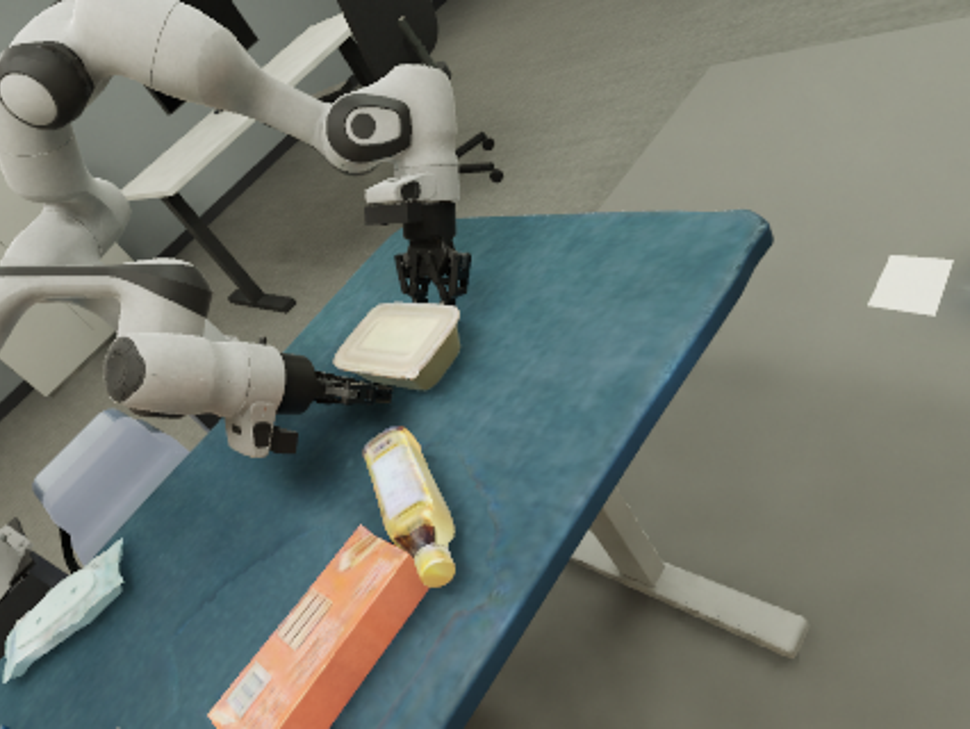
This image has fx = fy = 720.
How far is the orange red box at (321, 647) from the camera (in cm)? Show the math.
True span ≈ 9.9 cm
Endpoints: (284, 618), (362, 680)
Apparent span = √((362 − 284)² + (680 − 618)²) = 100 px
Distance from the camera = focal length × true span / apparent span = 720 × 9.9 / 100 = 71.3 cm
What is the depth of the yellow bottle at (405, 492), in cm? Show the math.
True span ≈ 6.2 cm
Endpoints: (378, 505), (432, 480)
Apparent span = √((432 − 378)² + (505 − 480)²) = 60 px
Distance from the camera = focal length × true span / apparent span = 720 × 6.2 / 60 = 74.4 cm
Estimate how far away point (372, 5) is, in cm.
258.1
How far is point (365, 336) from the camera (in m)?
1.027
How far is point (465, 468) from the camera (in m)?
0.809
